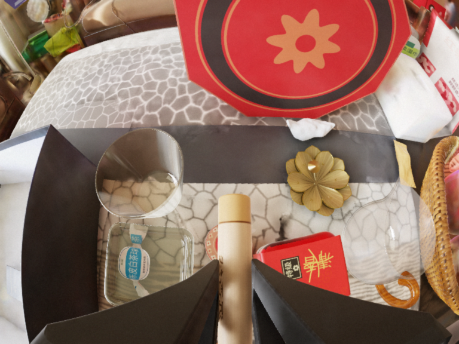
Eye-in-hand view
TCP to the clear cup at pixel x=154, y=169 along tool axis: 16.0 centimetres
lateral gap from the fingertips to the clear glass pitcher: 21.1 centimetres right
sideways move to the clear cup at pixel x=154, y=169: 9.5 centimetres left
the blue white wrapped sweet at pixel x=136, y=260 left/right from fingers: 9.7 centimetres left
the white package at pixel x=422, y=103 in-plane end effector correction: 29.3 centimetres right; 13.3 centimetres up
jaw tips to the blue white wrapped sweet at pixel x=136, y=260 forward along the tool axis: 8.6 centimetres
